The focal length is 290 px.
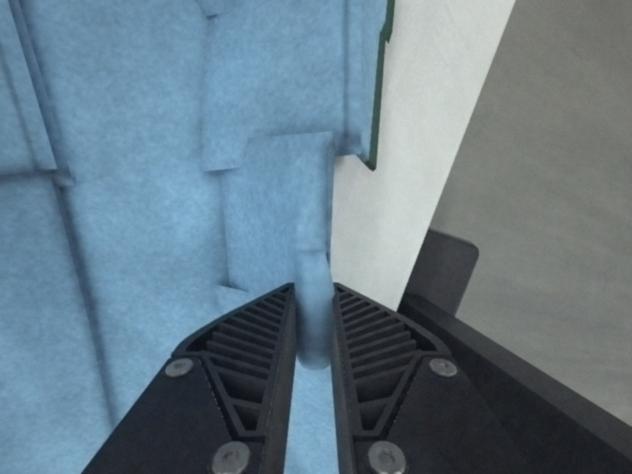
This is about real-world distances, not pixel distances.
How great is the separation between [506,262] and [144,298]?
1.570 meters

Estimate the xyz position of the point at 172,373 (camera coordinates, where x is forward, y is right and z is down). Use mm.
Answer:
(56, -28, 26)

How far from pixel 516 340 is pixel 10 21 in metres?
1.944

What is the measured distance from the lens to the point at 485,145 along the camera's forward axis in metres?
1.176

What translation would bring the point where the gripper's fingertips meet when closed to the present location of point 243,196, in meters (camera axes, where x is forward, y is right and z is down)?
(0.038, -0.035, -0.049)

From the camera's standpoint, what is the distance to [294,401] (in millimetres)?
184

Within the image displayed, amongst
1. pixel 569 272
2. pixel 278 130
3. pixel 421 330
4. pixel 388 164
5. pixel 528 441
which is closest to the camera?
pixel 421 330

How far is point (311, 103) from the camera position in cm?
12.0

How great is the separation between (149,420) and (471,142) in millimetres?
1337

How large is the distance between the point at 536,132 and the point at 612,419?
1183 mm

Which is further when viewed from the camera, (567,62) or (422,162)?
(567,62)

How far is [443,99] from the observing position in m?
0.201

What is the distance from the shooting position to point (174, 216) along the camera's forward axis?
0.503ft

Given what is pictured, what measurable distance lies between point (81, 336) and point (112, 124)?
109 mm

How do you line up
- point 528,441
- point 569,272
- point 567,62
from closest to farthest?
point 528,441 < point 567,62 < point 569,272

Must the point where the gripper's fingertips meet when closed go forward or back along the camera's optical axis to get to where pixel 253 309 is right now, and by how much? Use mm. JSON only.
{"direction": "back", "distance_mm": 21}

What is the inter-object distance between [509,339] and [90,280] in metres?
1.835

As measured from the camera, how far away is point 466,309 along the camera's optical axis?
135.0 centimetres

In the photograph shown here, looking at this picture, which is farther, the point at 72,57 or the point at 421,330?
the point at 72,57

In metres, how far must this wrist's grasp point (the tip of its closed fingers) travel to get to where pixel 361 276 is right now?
0.113

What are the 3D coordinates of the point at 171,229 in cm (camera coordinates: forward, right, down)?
(15.4, -7.7, -0.4)

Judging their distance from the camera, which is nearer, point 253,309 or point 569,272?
point 253,309

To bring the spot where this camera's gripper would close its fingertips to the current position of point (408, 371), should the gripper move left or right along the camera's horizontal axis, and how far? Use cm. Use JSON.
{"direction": "right", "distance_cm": 1.9}

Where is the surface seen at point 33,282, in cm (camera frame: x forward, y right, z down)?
(13.9, -13.5, 2.2)

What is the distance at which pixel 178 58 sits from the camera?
14.0 centimetres

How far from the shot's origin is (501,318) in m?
1.449

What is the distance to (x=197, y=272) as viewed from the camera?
163mm
